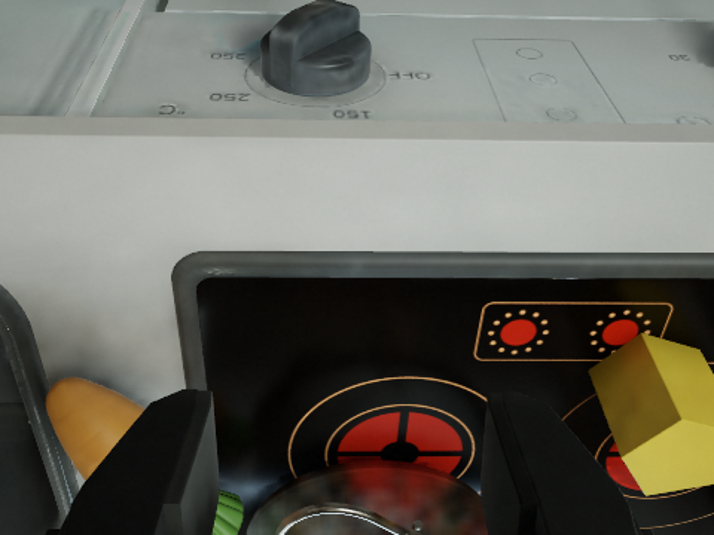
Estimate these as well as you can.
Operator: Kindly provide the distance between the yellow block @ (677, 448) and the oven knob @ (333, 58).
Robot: Close to 6.9 inches.
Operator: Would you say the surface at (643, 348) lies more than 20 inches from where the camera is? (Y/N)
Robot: N
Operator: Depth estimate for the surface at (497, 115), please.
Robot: It's roughly 10.6 inches from the lens.
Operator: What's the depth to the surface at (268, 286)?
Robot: It's roughly 10.3 inches from the lens.
